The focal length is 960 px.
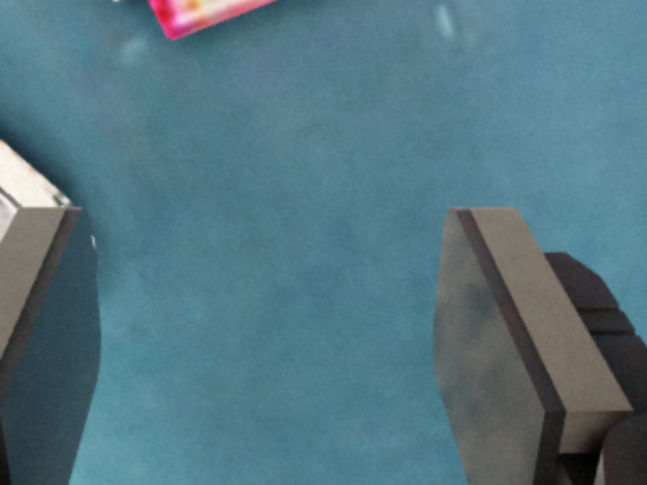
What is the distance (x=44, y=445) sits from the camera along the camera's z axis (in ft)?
0.28

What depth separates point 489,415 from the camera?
0.289 ft

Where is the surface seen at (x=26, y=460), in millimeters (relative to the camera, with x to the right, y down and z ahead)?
(-24, 18, 77)

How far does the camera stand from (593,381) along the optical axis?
2.98 inches

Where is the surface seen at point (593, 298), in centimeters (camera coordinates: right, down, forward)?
(2.6, 0.5, 9.4)

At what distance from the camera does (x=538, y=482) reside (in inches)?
2.97

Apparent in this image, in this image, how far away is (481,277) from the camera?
91mm

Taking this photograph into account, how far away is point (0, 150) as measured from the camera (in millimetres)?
272

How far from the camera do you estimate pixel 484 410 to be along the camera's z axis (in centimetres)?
9.0

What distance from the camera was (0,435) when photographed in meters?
0.07

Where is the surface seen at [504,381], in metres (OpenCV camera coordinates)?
(0.015, 0.012, 0.083)

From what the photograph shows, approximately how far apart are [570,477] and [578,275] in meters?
0.03

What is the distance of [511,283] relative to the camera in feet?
0.29
